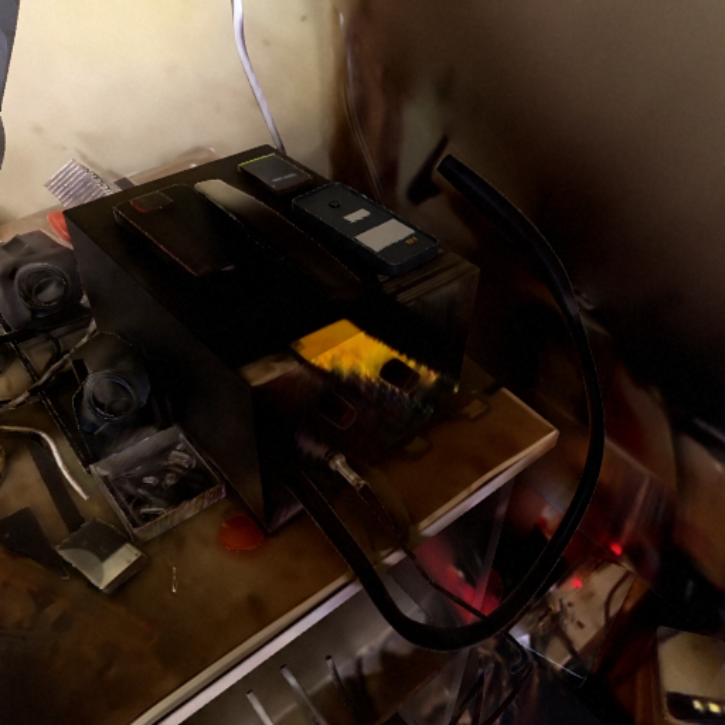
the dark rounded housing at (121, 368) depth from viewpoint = 54.8 centimetres
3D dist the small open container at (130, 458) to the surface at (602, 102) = 51.8 centimetres
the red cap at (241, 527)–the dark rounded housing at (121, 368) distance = 15.0 centimetres
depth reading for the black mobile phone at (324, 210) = 55.5 centimetres
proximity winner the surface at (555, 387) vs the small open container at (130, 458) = the small open container at (130, 458)
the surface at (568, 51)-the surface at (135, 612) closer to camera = the surface at (135, 612)
